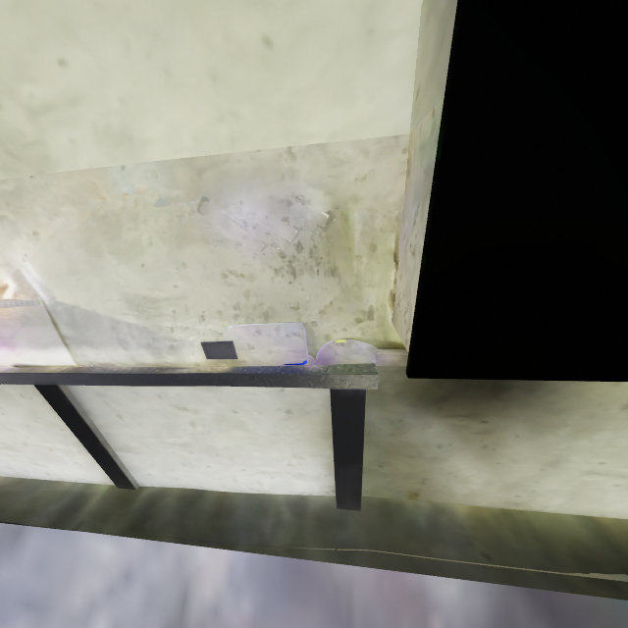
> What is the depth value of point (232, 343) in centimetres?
Approximately 71.3 centimeters
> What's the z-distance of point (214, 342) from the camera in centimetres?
Approximately 71.8 centimeters
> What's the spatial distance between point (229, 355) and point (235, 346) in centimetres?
Approximately 4.3 centimeters
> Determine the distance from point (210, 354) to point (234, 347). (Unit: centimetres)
Approximately 9.7 centimeters
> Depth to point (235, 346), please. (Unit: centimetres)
Approximately 72.4 centimeters
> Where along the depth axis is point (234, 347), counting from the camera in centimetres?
Approximately 72.0 centimeters
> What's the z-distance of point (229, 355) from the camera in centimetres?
Approximately 73.6 centimeters
